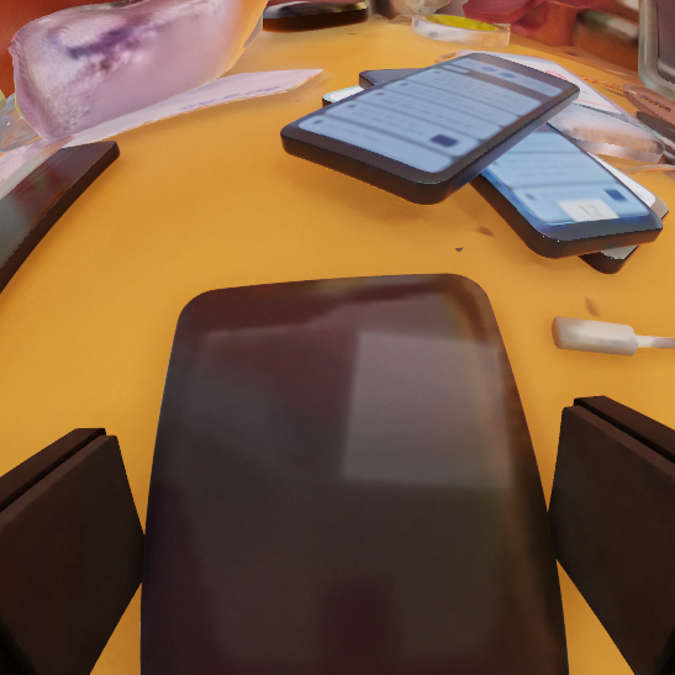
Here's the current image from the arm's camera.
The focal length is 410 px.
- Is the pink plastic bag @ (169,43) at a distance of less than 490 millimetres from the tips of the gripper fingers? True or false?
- true
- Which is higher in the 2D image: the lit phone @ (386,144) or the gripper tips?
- The lit phone @ (386,144) is higher in the 2D image.
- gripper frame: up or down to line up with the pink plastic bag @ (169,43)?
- Go up.
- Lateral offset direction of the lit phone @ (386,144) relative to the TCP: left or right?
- Right, no doubt.
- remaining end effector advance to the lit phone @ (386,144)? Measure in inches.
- About 2.9 inches.
